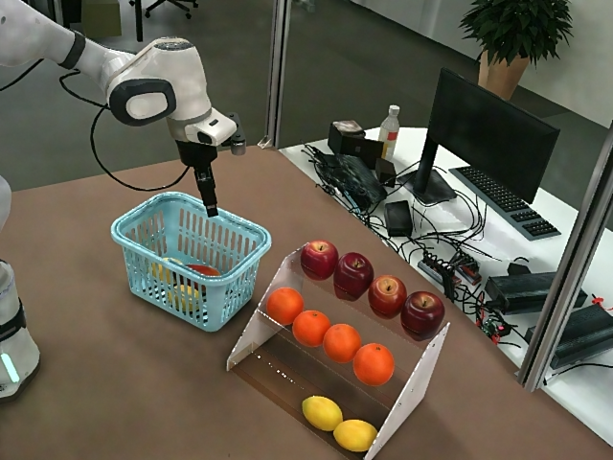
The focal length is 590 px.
Looking at this photo, what's the depth of the drink bottle at x=388, y=130?
Answer: Roughly 205.8 centimetres.
How far is the orange at x=338, y=335 from me, looking through this camera?
Answer: Roughly 114.0 centimetres.
depth of the light blue basket at x=170, y=218
Answer: Roughly 147.1 centimetres.
Please identify which of the dark red apple at x=353, y=269 and point x=47, y=237 is nearest the camera.
Answer: The dark red apple at x=353, y=269.
Find the distance between the yellow lemon at x=326, y=415 and the camera.
Answer: Roughly 113.3 centimetres.
